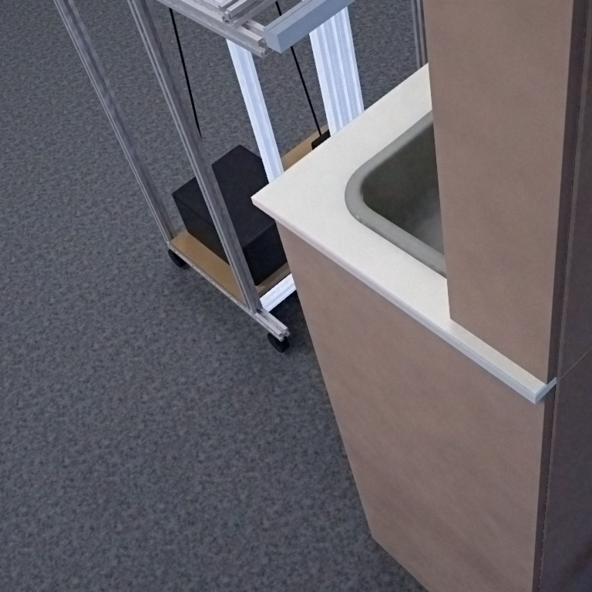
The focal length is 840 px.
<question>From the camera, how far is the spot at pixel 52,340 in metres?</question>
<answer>The spot at pixel 52,340 sits about 1.53 metres away.</answer>
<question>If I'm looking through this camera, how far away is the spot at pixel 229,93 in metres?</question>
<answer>Around 1.88 metres.</answer>
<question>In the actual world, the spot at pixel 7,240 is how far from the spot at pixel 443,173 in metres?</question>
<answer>Somewhere around 1.44 metres.</answer>
